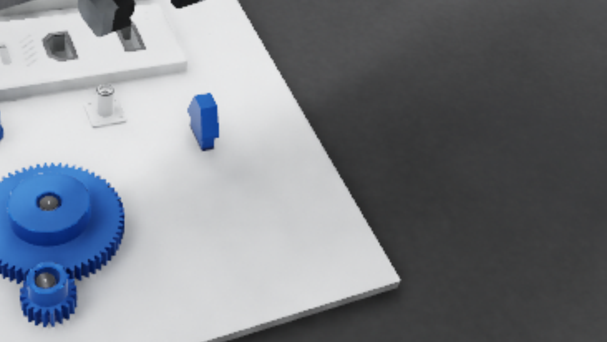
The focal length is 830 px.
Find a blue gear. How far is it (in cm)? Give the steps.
Position in the image: (33, 302)
Opposite edges: (48, 262), (48, 322)
Size in the image = 322 − 262 = 60 px
Physical size ≈ 2.5 cm
Distance from the camera = focal length × physical size ÷ size in the image = 830 × 2.5 ÷ 60 = 34.6 cm
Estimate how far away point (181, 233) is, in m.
0.387
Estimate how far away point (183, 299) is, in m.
0.365
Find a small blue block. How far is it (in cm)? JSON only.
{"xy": [198, 108], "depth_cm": 40.9}
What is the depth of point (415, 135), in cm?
47.6
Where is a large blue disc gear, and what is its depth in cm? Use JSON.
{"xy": [20, 224], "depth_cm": 34.8}
